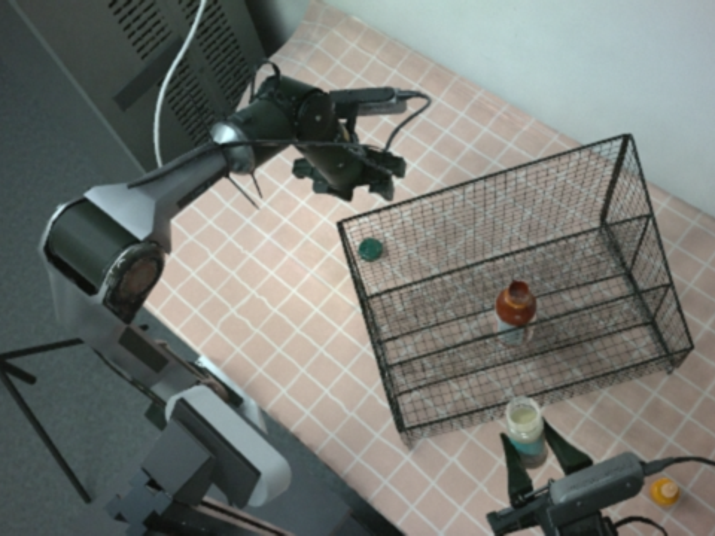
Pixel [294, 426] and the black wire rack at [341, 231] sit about 0.309 meters from each other.
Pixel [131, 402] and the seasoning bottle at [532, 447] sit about 1.359 meters from each other.
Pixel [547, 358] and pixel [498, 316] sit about 0.145 meters from each other.
